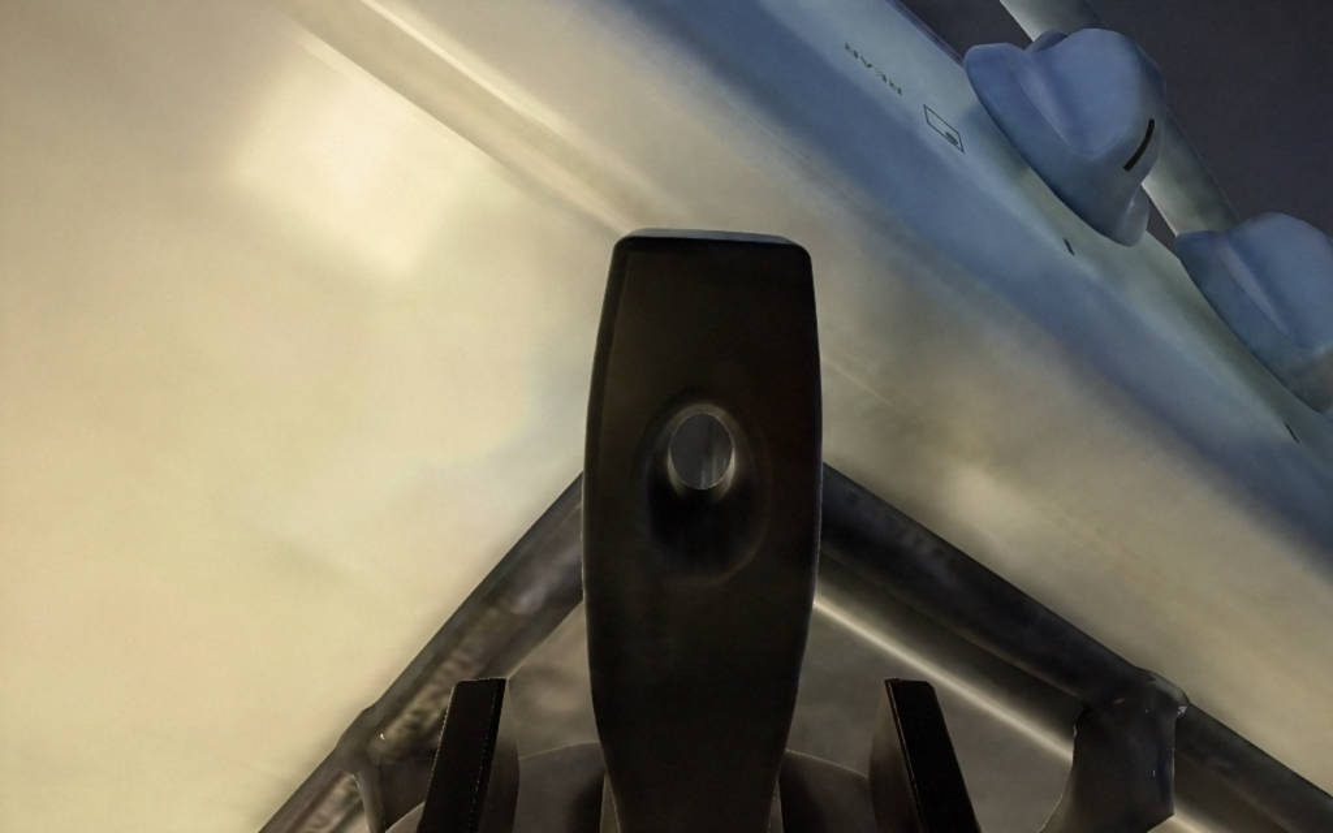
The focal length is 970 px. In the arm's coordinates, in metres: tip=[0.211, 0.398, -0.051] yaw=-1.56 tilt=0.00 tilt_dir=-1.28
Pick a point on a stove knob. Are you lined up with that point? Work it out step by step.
Stove knob: at (1074, 86)
Where the gripper would land: (687, 583)
Error right in the picture ≈ 0.086 m
Error up in the picture ≈ 0.058 m
Picture right, in the arm's axes = (cos(yaw), sin(yaw)) = (cos(-1.56), sin(-1.56)) = (0.011, -1.000)
Picture up, in the arm's axes = (-sin(yaw), cos(yaw)) = (1.000, 0.011)
Move = error right × picture right + error up × picture up = 0.086 × (0.011, -1.000) + 0.058 × (1.000, 0.011) = (0.059, -0.085) m
Goal = tip + move = (0.211, 0.398) + (0.059, -0.085) = (0.270, 0.313) m
Distance to move = √(0.059² + (-0.085)²) = 0.103 m
Lined up (within 0.02 m)? 0.103 ≥ 0.02, so no
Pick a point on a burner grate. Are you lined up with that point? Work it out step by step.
Burner grate: at (1134, 797)
Where the gripper would land: (687, 583)
Error right in the picture ≈ 0.092 m
Error up in the picture ≈ -0.063 m
Picture right, in the arm's axes = (cos(yaw), sin(yaw)) = (cos(-1.56), sin(-1.56)) = (0.011, -1.000)
Picture up, in the arm's axes = (-sin(yaw), cos(yaw)) = (1.000, 0.011)
Move = error right × picture right + error up × picture up = 0.092 × (0.011, -1.000) + (-0.063) × (1.000, 0.011) = (-0.062, -0.093) m
Goal = tip + move = (0.211, 0.398) + (-0.062, -0.093) = (0.149, 0.305) m
Distance to move = √((-0.062)² + (-0.093)²) = 0.112 m
Lined up (within 0.02 m)? 0.112 ≥ 0.02, so no
